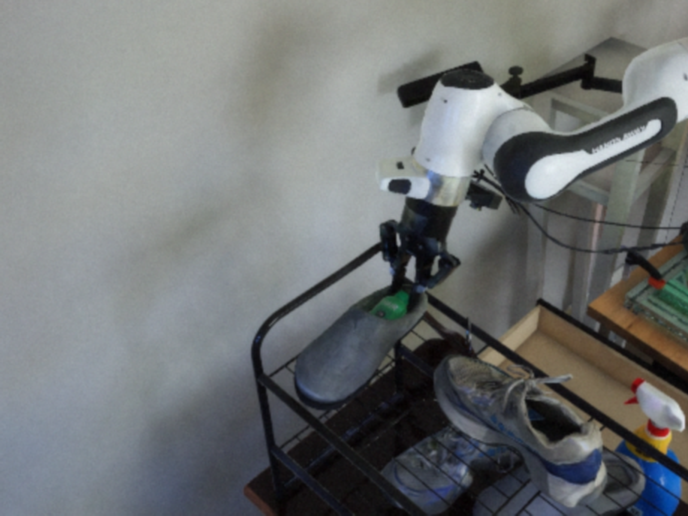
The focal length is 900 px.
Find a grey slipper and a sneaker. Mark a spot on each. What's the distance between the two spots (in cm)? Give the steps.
Grey slipper: pixel (337, 364), depth ≈ 124.1 cm
Sneaker: pixel (488, 400), depth ≈ 118.3 cm
Difference across the image ≈ 20.5 cm
Depth difference = 124.1 − 118.3 = 5.8 cm
Straight-line distance = √(difference across the image² + depth difference²) = √(20.5² + 5.8²) = 21.3 cm
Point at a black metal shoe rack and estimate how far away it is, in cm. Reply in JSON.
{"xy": [337, 506], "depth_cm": 133.2}
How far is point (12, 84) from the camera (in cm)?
116.1
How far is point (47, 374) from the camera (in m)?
1.44
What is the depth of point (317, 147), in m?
1.64
